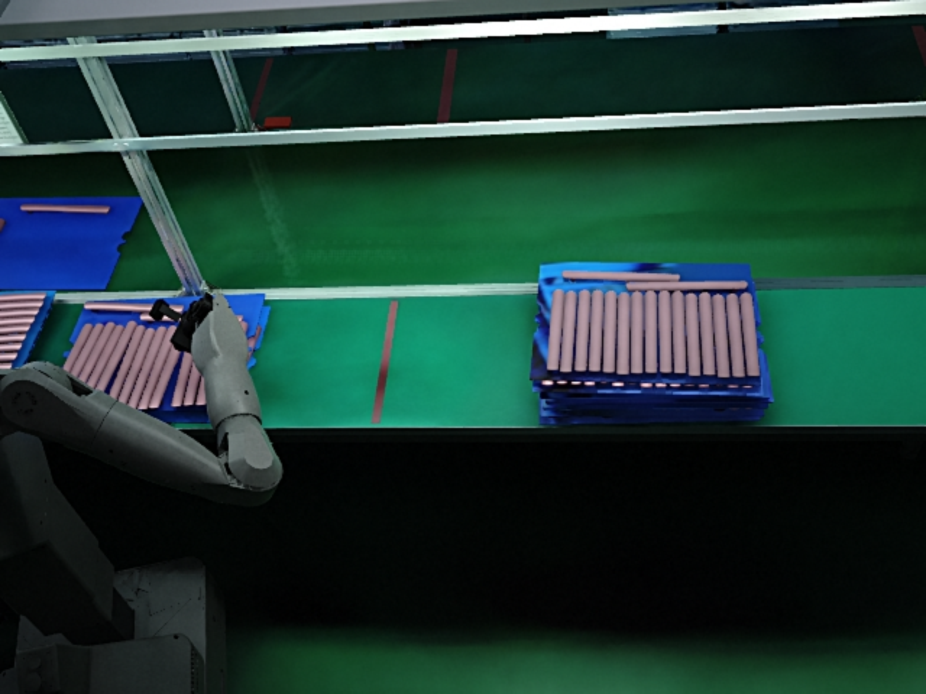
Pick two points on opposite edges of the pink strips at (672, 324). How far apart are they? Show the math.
True size ≈ 44.9 cm
Edges: (550, 321), (755, 327)
Size in pixels = √((755 - 550)² + (327 - 321)²) = 205 px
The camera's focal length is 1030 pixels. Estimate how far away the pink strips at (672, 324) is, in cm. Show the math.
Distance = focal length × true size / size in pixels = 1030 × 44.9 / 205 = 225.6 cm
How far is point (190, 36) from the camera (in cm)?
382.1
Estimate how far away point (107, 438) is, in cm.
189.0
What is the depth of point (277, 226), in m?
2.854
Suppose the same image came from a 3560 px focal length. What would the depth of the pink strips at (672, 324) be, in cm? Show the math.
Distance = focal length × true size / size in pixels = 3560 × 44.9 / 205 = 779.7 cm
